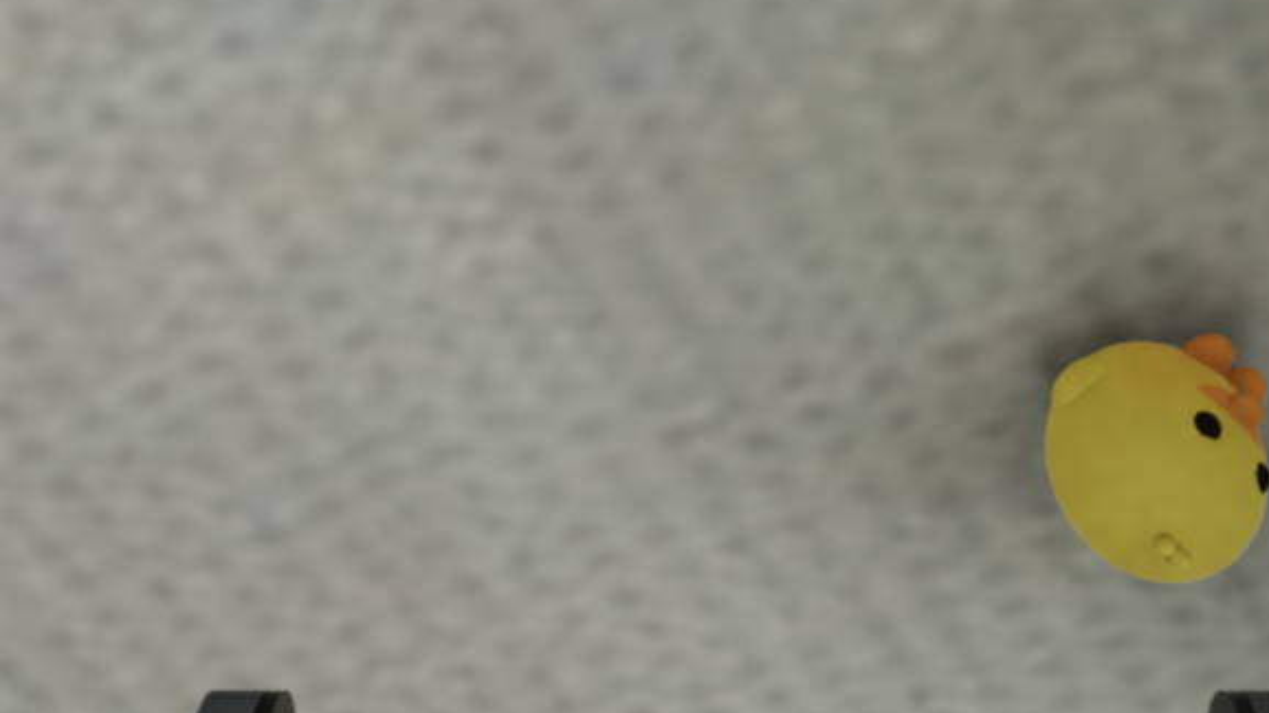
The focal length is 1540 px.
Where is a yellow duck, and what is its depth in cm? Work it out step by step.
Position in the image: (1144, 423)
Edges: (1152, 341), (1163, 582)
Size in pixels = sqrt((1163 - 1152)^2 + (582 - 341)^2) = 241 px
Real size ≈ 3.5 cm
Distance = focal length * real size / size in pixels = 1540 * 3.5 / 241 = 22.4 cm
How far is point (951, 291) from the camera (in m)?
0.236
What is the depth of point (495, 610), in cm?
26.5
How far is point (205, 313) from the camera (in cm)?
23.8
